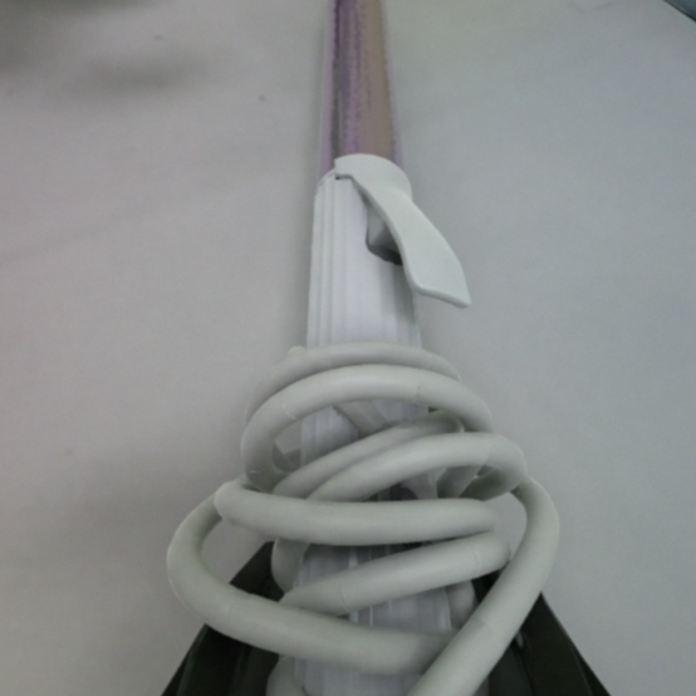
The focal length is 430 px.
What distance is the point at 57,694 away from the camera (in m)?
0.12

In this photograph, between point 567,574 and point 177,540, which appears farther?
point 567,574

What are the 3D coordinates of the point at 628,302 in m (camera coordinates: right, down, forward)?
(0.112, -0.018, 0.167)

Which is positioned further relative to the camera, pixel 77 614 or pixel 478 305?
pixel 478 305

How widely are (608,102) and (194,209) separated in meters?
0.21

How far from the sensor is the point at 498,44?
0.23 meters

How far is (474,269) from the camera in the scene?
171 millimetres

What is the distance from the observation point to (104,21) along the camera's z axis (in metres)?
0.23

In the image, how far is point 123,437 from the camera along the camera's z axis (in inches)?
5.66

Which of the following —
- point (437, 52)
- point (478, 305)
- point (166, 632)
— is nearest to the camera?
point (166, 632)

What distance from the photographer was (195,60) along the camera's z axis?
0.22 m

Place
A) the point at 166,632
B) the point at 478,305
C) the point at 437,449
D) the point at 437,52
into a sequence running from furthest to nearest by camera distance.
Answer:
the point at 437,52, the point at 478,305, the point at 166,632, the point at 437,449

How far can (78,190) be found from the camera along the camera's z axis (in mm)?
183

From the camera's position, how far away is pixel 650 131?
20.5 cm

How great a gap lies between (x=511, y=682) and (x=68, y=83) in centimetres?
27.6

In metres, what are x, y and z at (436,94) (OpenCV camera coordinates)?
(0.045, -0.127, 0.211)

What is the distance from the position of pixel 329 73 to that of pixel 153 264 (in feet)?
0.32

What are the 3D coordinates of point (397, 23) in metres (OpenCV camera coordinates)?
(0.028, -0.181, 0.233)

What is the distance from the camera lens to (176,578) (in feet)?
0.21

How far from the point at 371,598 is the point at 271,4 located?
0.953 feet

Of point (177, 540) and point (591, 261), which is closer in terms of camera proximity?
point (177, 540)

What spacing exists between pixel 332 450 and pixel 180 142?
17.4 cm

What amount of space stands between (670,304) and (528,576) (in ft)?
0.51
